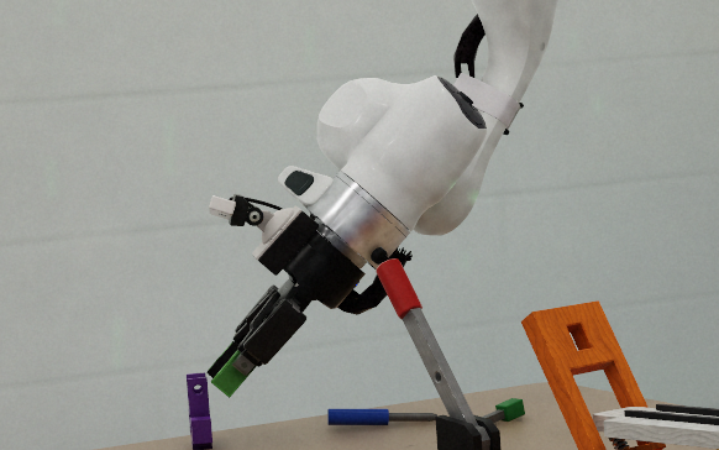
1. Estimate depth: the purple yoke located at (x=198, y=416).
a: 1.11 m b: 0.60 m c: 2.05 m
c
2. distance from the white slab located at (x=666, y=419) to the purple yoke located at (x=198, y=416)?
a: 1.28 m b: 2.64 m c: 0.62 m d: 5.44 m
c
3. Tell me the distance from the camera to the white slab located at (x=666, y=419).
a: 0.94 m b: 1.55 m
b
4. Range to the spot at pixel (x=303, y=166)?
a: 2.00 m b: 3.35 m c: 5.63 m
b
